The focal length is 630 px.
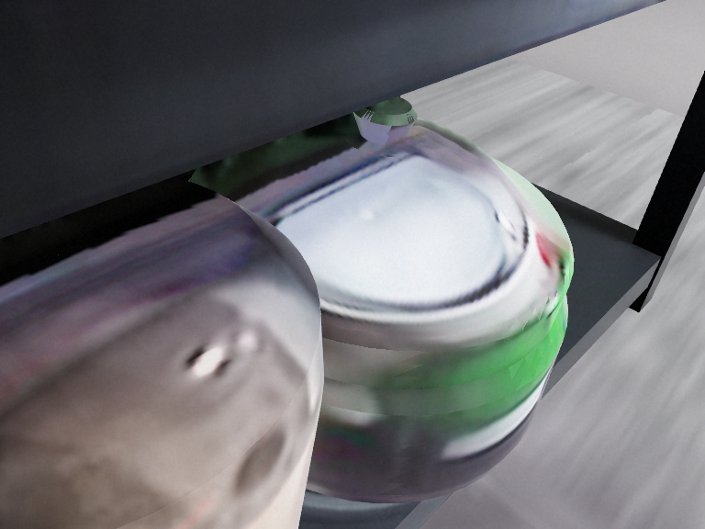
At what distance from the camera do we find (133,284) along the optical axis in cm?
24.0

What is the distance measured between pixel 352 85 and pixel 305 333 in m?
0.11

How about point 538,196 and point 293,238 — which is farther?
point 538,196

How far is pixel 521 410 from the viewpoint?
0.36 m

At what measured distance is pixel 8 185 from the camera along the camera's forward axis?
0.361ft

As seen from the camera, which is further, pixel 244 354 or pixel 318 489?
pixel 318 489

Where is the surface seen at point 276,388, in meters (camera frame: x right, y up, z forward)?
(-0.027, -0.045, 0.229)

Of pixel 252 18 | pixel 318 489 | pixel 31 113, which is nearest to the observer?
pixel 31 113

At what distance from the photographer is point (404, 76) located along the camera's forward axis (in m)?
0.18

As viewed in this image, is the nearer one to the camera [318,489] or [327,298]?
[327,298]

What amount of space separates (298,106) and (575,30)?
0.491 ft

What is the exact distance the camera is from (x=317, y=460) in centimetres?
34.7

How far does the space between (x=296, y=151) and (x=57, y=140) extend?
0.886 feet

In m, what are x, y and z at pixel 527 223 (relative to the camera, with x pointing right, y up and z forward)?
(0.104, 0.024, 0.375)

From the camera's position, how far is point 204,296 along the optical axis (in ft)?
0.79

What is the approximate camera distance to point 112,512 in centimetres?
20.0

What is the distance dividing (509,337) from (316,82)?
0.20m

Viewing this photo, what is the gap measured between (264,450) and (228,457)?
0.052 feet

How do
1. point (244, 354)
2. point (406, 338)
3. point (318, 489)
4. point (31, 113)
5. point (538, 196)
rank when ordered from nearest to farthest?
point (31, 113) < point (244, 354) < point (406, 338) < point (318, 489) < point (538, 196)

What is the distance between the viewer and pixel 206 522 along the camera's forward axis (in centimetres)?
21.8

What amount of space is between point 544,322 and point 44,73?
289mm

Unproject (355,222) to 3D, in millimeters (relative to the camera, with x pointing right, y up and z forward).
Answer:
(2, 22, 330)

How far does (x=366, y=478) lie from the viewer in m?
0.35
